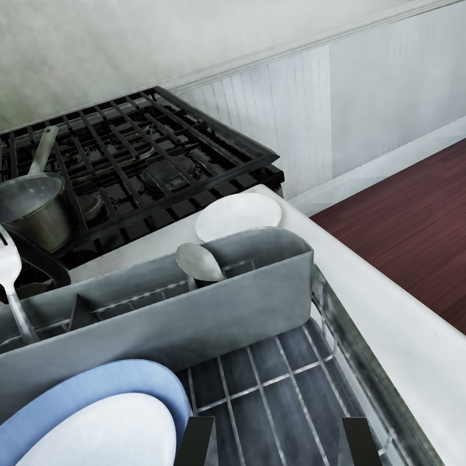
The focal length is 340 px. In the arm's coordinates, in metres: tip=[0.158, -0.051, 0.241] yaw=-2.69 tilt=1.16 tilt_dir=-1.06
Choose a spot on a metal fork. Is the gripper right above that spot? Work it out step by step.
Metal fork: pixel (0, 262)
Where the gripper would land: below the image
Offset right in the image ≈ -0.224 m
Offset up in the image ≈ 0.155 m
Image right, in the arm's axes = (cos(yaw), sin(yaw)) = (cos(-2.69), sin(-2.69)) = (-0.900, -0.436)
Image up, in the arm's axes = (-sin(yaw), cos(yaw)) = (0.436, -0.900)
Move = offset right × image right + offset up × image up = -0.224 × (-0.900, -0.436) + 0.155 × (0.436, -0.900) = (0.269, -0.042) m
Goal = tip + move = (0.158, -0.051) + (0.269, -0.042) = (0.427, -0.093) m
Length of the move = √(0.269² + (-0.042)²) = 0.272 m
Lined up (within 0.02 m)? 0.272 ≥ 0.02, so no
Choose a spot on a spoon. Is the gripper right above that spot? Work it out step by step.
Spoon: pixel (208, 270)
Where the gripper would land: below the image
Offset right in the image ≈ -0.072 m
Offset up in the image ≈ 0.175 m
Image right, in the arm's axes = (cos(yaw), sin(yaw)) = (cos(-2.69), sin(-2.69)) = (-0.900, -0.436)
Image up, in the arm's axes = (-sin(yaw), cos(yaw)) = (0.436, -0.900)
Move = offset right × image right + offset up × image up = -0.072 × (-0.900, -0.436) + 0.175 × (0.436, -0.900) = (0.141, -0.126) m
Goal = tip + move = (0.158, -0.051) + (0.141, -0.126) = (0.299, -0.177) m
Length of the move = √(0.141² + (-0.126)²) = 0.189 m
Lined up (within 0.02 m)? 0.189 ≥ 0.02, so no
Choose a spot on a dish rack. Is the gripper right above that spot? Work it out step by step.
Dish rack: pixel (356, 351)
Where the gripper would land: below the image
Offset right in the image ≈ 0.048 m
Offset up in the image ≈ 0.113 m
Image right, in the arm's axes = (cos(yaw), sin(yaw)) = (cos(-2.69), sin(-2.69)) = (-0.900, -0.436)
Image up, in the arm's axes = (-sin(yaw), cos(yaw)) = (0.436, -0.900)
Move = offset right × image right + offset up × image up = 0.048 × (-0.900, -0.436) + 0.113 × (0.436, -0.900) = (0.006, -0.123) m
Goal = tip + move = (0.158, -0.051) + (0.006, -0.123) = (0.164, -0.174) m
Length of the move = √(0.006² + (-0.123)²) = 0.123 m
Lined up (within 0.02 m)? 0.123 ≥ 0.02, so no
